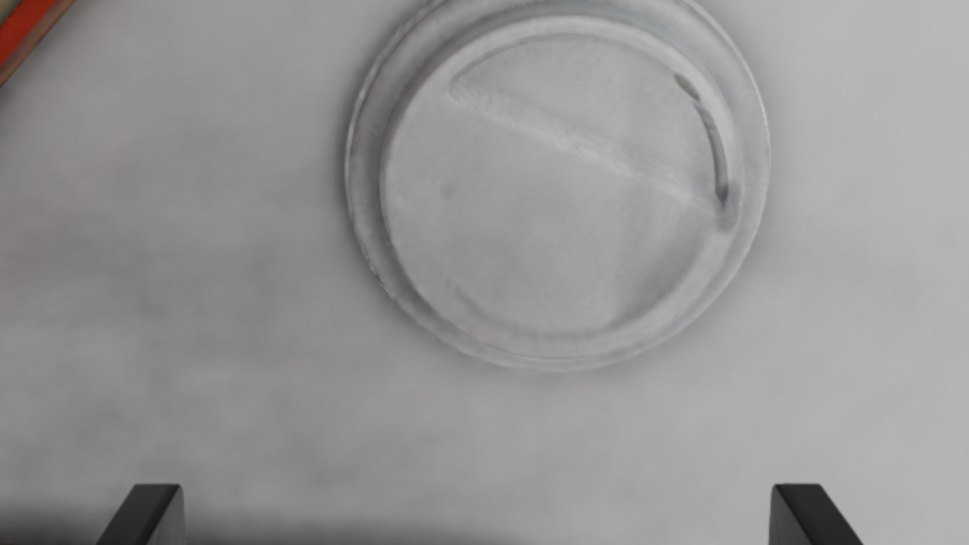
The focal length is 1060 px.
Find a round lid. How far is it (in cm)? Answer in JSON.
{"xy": [607, 106], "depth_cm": 21.4}
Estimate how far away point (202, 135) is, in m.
0.232
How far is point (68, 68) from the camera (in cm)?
22.7
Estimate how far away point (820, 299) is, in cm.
24.4
